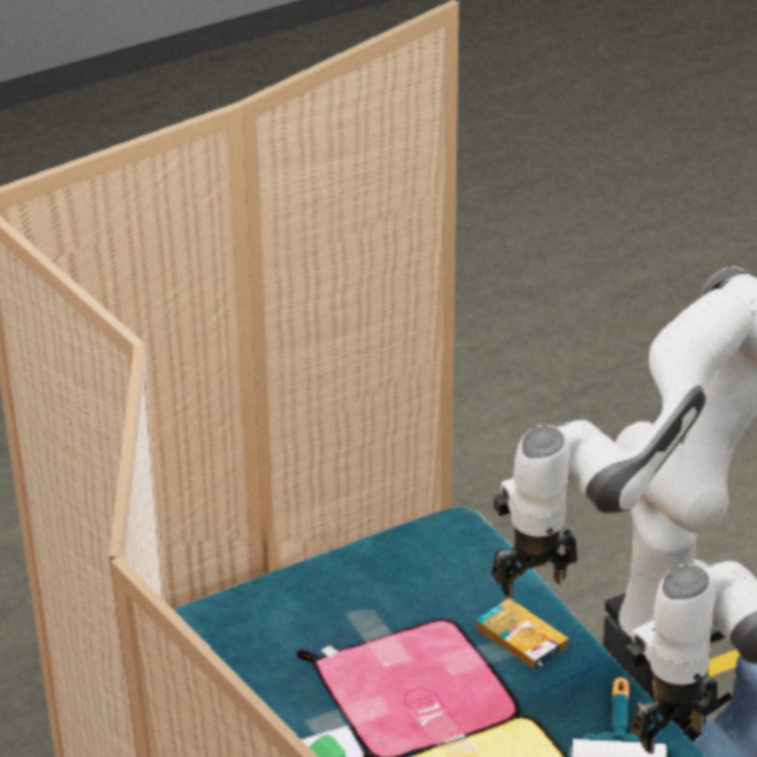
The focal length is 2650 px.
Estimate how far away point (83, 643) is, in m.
4.543
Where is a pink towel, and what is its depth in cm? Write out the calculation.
Position in the image: (444, 674)
Endpoints: (332, 698), (501, 645)
Span in the image = √((501 − 332)² + (698 − 645)²) = 177 px
Physical span ≈ 33.0 cm
Depth = focal length × physical span / span in the image = 2650 × 33.0 / 177 = 494.1 cm
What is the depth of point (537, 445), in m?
4.251
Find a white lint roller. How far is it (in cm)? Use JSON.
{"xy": [601, 746], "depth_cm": 450.3}
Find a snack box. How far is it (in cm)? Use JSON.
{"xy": [518, 625], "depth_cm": 477.3}
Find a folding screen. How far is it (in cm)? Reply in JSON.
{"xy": [316, 297], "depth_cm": 473.9}
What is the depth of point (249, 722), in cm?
331.7
